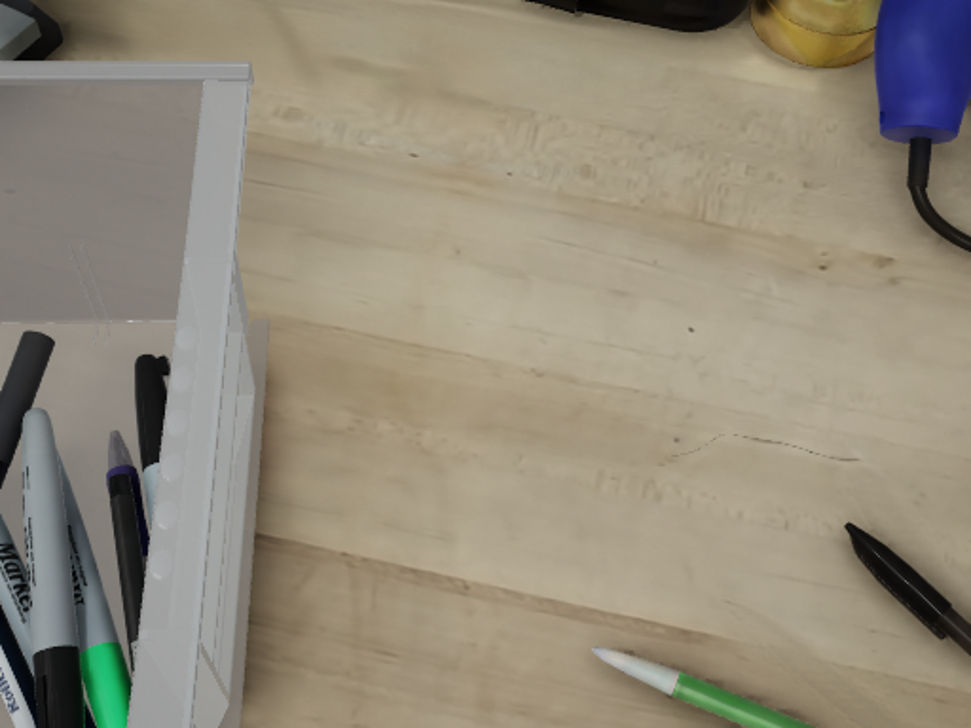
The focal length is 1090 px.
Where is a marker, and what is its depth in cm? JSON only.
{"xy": [55, 618], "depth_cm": 34.3}
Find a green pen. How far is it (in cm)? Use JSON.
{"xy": [676, 689], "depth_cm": 36.0}
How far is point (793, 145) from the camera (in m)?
0.50
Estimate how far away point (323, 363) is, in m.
0.43
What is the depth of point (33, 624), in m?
0.34
